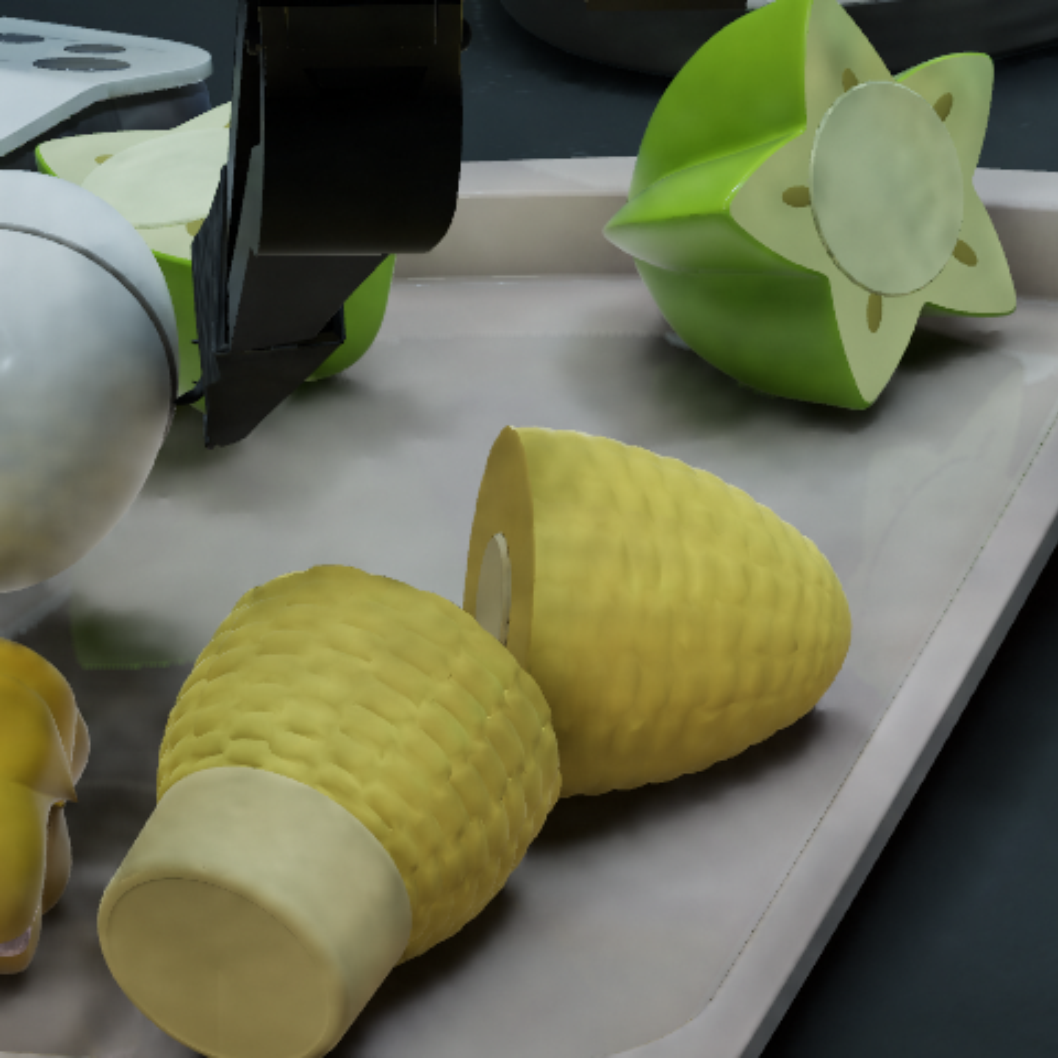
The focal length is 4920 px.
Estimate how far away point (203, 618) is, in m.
0.56
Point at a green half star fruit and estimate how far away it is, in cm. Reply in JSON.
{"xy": [810, 234], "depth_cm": 57.6}
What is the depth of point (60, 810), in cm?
49.5
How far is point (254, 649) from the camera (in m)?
0.47
